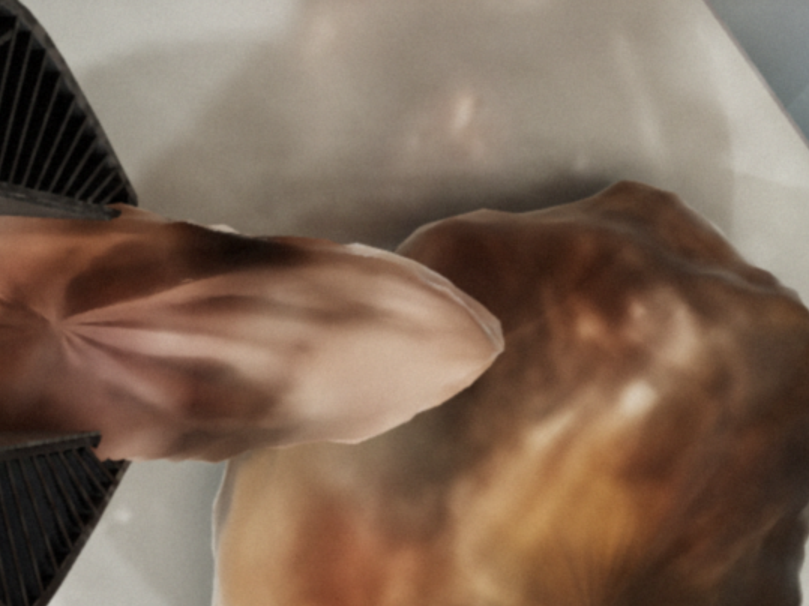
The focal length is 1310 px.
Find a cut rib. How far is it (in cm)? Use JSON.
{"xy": [152, 339], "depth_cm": 18.7}
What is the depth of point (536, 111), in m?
0.29
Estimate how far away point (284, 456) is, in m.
0.26
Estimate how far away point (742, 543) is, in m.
0.28
